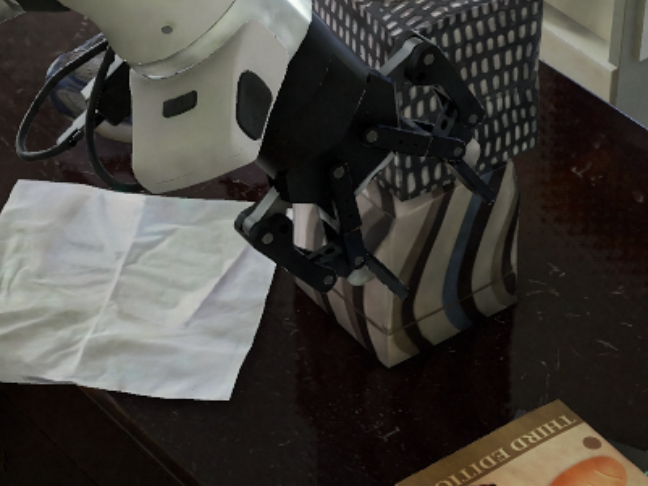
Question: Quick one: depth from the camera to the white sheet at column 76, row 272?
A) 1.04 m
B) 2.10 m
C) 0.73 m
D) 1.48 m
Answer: D)

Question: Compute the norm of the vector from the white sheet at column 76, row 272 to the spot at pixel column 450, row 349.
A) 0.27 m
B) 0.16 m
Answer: A)

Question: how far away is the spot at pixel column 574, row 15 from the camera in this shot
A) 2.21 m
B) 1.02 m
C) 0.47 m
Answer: A)

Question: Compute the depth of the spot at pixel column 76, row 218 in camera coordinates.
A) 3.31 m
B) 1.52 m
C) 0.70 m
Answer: B)

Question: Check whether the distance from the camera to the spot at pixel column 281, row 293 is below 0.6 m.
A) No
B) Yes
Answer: A)

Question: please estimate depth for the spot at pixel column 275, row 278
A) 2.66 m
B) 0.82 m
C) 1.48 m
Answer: C)

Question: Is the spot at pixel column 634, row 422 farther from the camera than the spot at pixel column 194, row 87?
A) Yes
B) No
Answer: A)

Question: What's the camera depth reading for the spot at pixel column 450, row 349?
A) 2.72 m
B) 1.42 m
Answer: B)

